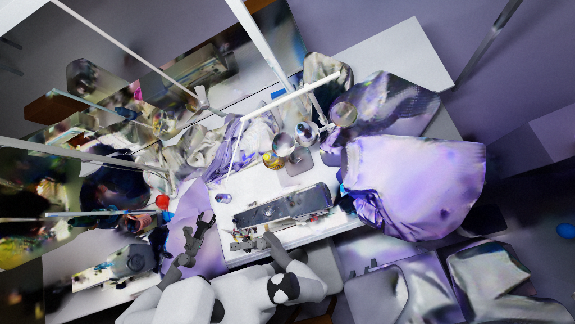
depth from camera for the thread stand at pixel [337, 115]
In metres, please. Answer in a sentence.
Looking through the camera, the thread stand at pixel [337, 115] is about 1.21 m away.
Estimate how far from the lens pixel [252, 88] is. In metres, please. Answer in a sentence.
The camera is separated from pixel [252, 88] by 1.66 m.
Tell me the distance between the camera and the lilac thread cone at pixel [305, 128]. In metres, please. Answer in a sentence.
Relative to the camera, the lilac thread cone at pixel [305, 128] sits at a depth of 1.12 m.
